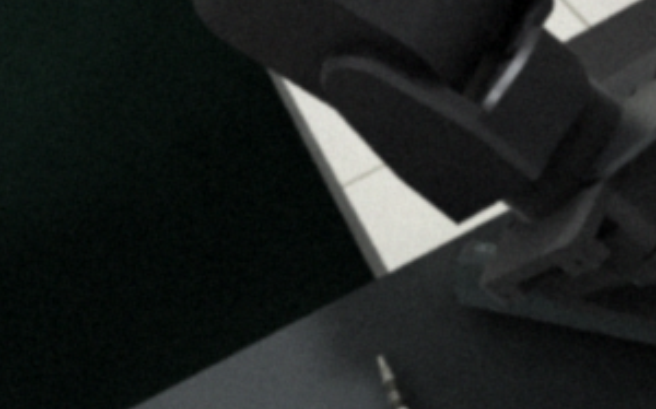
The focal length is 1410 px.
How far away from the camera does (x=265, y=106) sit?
1.159m

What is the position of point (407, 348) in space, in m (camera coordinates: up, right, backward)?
(-0.064, 0.035, -0.632)

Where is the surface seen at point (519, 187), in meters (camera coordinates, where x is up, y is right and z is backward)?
(0.006, 0.067, -0.499)

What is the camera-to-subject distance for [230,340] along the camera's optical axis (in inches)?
51.30

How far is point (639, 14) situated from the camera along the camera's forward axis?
151.5 centimetres

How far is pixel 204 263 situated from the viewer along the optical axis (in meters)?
1.236

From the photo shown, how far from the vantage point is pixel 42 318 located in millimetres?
1205

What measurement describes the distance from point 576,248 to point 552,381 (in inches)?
4.78

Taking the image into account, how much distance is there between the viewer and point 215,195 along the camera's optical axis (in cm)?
119.6

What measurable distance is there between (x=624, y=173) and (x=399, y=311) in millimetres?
174

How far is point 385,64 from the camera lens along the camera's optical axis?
0.488m

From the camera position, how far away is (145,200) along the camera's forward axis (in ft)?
3.842

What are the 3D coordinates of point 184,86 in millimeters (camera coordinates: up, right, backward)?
(94, -114, -1117)

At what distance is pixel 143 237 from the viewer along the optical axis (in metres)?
1.194
